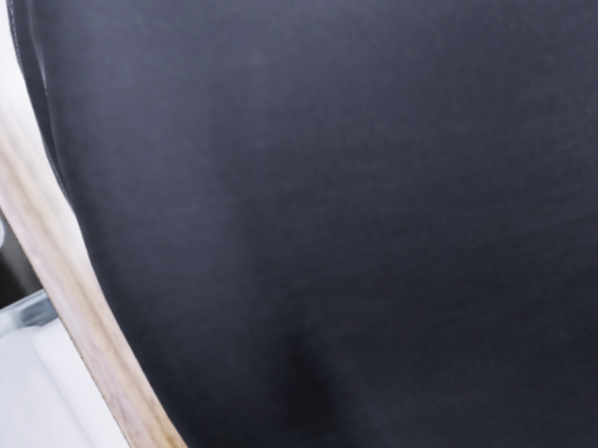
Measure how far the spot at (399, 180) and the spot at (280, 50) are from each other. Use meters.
0.049 m
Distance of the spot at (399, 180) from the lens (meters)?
0.202 m
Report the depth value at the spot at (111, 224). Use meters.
0.190 m
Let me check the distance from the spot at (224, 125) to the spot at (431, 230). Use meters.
0.066 m
